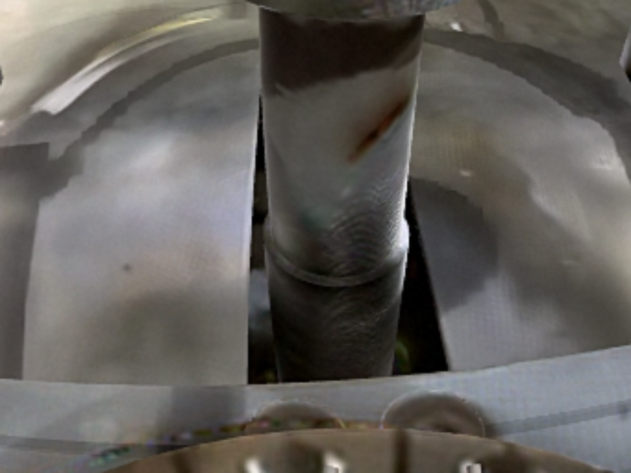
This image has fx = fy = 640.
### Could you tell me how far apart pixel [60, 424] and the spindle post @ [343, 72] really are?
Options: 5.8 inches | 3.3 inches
3.3 inches

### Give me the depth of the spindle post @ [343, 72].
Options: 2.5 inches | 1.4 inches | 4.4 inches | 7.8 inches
4.4 inches

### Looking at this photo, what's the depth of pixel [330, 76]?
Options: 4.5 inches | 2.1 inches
4.5 inches

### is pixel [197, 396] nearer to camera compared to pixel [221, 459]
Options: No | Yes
No

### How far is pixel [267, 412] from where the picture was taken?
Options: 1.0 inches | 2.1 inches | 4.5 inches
4.5 inches

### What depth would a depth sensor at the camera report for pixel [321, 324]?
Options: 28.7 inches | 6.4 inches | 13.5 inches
6.4 inches

